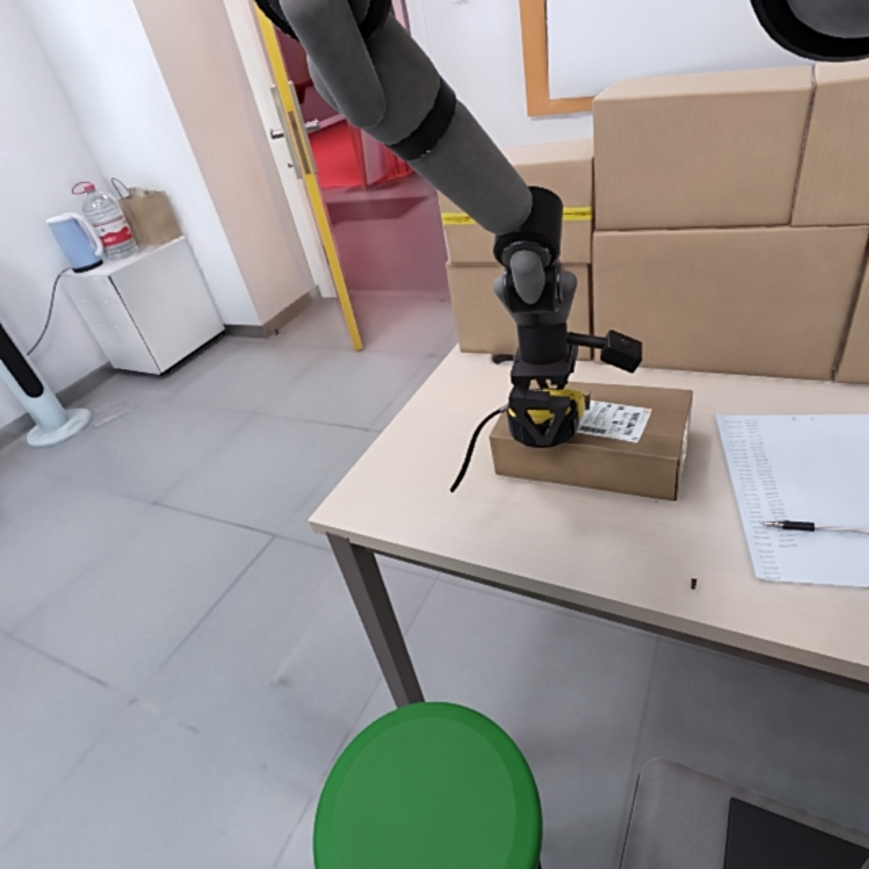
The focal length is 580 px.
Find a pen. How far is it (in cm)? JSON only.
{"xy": [839, 527], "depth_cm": 63.0}
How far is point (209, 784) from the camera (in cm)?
128.8
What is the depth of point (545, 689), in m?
1.321
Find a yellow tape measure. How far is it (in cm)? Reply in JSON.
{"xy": [518, 431], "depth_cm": 71.4}
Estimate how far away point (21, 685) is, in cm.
160.6
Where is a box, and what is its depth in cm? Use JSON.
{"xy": [720, 170], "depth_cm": 76.1}
